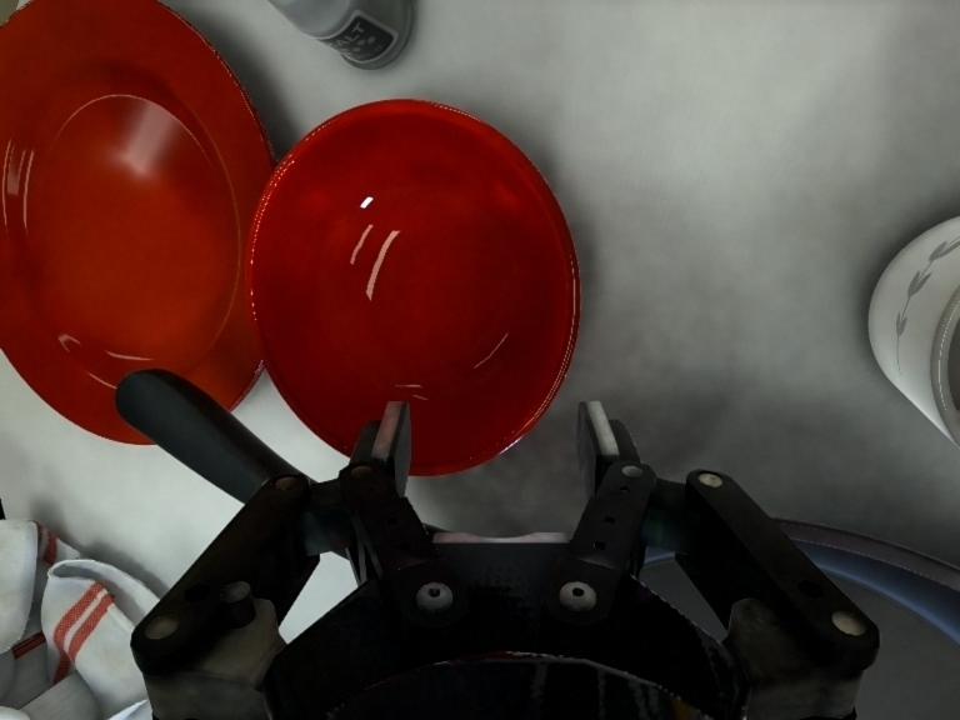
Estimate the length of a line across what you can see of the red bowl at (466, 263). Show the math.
Actual size ≈ 16.1 cm
Opposite edges: (413, 99), (413, 476)
Apparent size = 476 − 99 = 377 px
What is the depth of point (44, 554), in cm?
48.1
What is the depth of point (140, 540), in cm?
45.0
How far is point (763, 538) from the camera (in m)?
0.139
